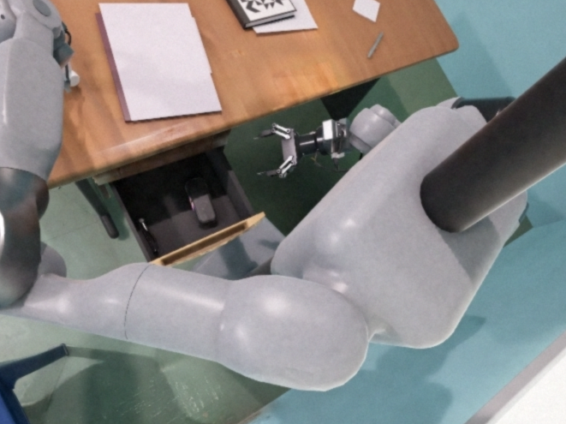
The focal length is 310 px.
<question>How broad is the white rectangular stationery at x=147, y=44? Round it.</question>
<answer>24 cm</answer>
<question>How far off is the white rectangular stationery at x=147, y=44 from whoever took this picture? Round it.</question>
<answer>78 cm</answer>
